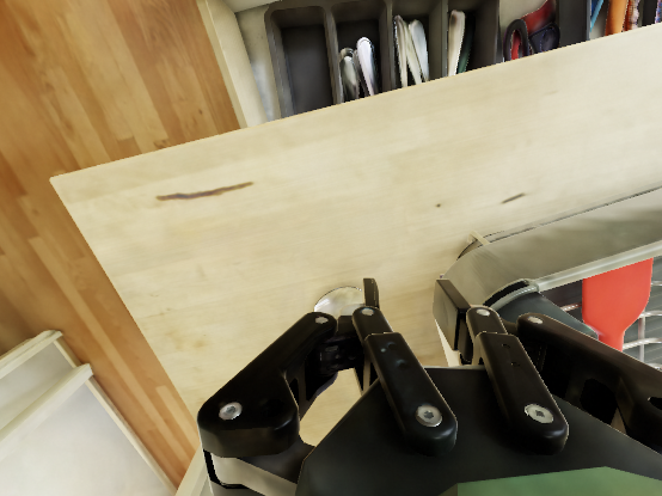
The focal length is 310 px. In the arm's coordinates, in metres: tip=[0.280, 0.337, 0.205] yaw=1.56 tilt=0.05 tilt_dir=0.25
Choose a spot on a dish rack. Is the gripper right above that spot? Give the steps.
Dish rack: pixel (639, 226)
Where the gripper would land: (381, 231)
Gap right in the image: about 0.142 m
Gap up in the image: about 0.033 m
Image right, in the arm's axes = (cos(yaw), sin(yaw)) = (cos(1.56), sin(1.56)) = (0.011, 1.000)
Image up, in the arm's axes = (-sin(yaw), cos(yaw)) = (-1.000, 0.011)
Move = gap right * image right + gap up * image up = 0.142 * (0.011, 1.000) + 0.033 * (-1.000, 0.011) = (-0.031, 0.142) m
New position = tip + move = (0.280, 0.337) + (-0.031, 0.142) = (0.249, 0.479) m
Length of the move = sqrt((-0.031)^2 + 0.142^2) = 0.145 m
Lined up (within 0.02 m)? 0.145 >= 0.02, so no
